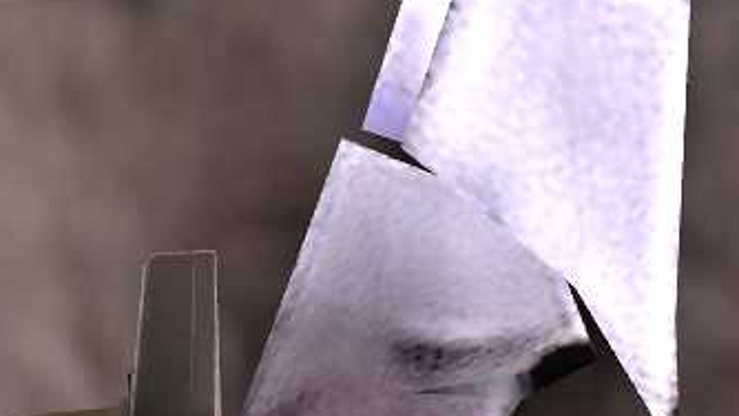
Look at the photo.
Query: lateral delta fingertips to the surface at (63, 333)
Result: Left by 2.1in.
